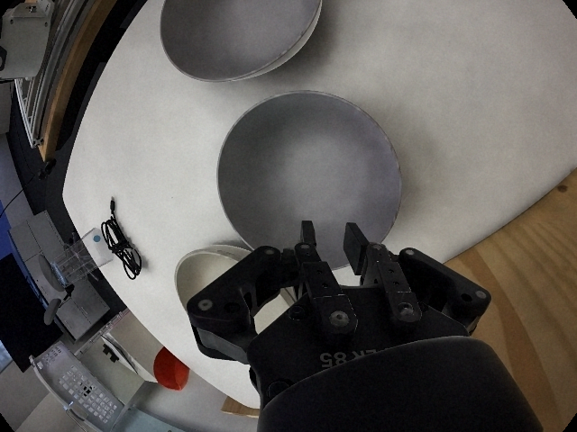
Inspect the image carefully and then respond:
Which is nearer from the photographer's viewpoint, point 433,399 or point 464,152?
point 433,399

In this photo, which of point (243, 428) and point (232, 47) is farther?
point (243, 428)

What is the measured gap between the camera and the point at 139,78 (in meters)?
0.272

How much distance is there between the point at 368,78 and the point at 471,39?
134 millimetres

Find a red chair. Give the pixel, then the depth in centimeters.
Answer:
(169,376), 71.0 centimeters

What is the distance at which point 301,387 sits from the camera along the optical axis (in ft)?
0.134

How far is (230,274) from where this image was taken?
9.9 cm

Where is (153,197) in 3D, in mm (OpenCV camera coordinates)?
(-219, -30, 349)

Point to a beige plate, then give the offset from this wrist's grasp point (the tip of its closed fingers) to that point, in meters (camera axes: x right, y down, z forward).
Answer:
(241, 252), offset (-0.088, 0.032, 0.122)

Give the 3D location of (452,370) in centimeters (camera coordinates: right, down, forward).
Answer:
(3.0, 2.8, 3.0)

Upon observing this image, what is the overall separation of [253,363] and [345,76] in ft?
0.817

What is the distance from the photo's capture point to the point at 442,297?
0.355 ft

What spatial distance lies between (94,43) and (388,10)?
1.710ft

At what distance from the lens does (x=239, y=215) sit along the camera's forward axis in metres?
0.251

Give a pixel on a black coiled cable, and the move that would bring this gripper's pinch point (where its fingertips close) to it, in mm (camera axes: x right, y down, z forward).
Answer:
[122, 246], offset (-356, 46, 221)

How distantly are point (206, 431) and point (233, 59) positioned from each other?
119.3 cm

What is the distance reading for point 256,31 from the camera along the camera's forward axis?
0.687 ft

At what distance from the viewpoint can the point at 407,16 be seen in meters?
0.165

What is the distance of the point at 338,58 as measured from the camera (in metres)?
0.206
